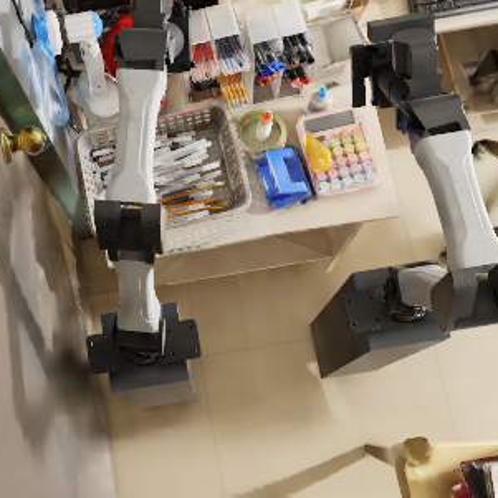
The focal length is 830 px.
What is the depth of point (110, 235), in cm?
113.7
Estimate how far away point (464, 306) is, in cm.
104.8
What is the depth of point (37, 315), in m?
1.425
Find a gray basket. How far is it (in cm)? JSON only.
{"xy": [237, 204], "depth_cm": 152.0}
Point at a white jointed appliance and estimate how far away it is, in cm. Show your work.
Position in the image: (103, 91)
Endpoints: (31, 38), (100, 22)
Size in pixels = √((100 - 31)² + (38 - 22)²) = 71 px
Physical size ≈ 12.1 cm
Distance = focal length × physical size / size in pixels = 830 × 12.1 / 71 = 141.5 cm
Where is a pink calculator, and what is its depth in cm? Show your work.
Position in the image: (356, 153)
Endpoints: (324, 110), (349, 193)
Size in pixels = √((349 - 324)² + (193 - 110)²) = 87 px
Physical size ≈ 16.1 cm
Distance = focal length × physical size / size in pixels = 830 × 16.1 / 87 = 153.6 cm
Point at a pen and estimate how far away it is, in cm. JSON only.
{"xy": [167, 154], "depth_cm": 156.1}
